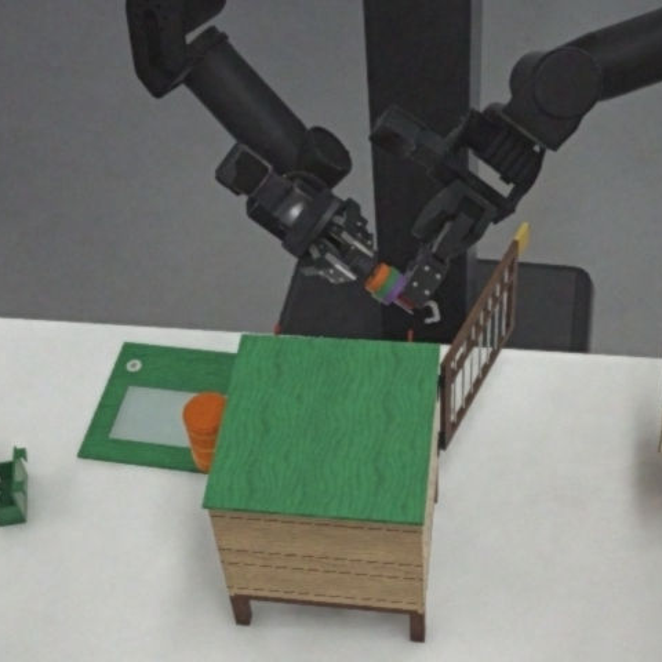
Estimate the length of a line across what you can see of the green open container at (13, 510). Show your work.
Real size ≈ 7.1 cm
Edge pixels: (8, 460), (8, 525)
Size in pixels = 525 − 460 = 65 px
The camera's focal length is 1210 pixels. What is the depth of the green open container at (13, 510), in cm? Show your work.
Distance = focal length × real size / size in pixels = 1210 × 7.1 / 65 = 132.2 cm
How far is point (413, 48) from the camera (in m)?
1.689
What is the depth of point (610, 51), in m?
1.275
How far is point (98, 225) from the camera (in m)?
2.855
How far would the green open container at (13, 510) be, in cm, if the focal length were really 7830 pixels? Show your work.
Distance = focal length × real size / size in pixels = 7830 × 7.1 / 65 = 855.3 cm
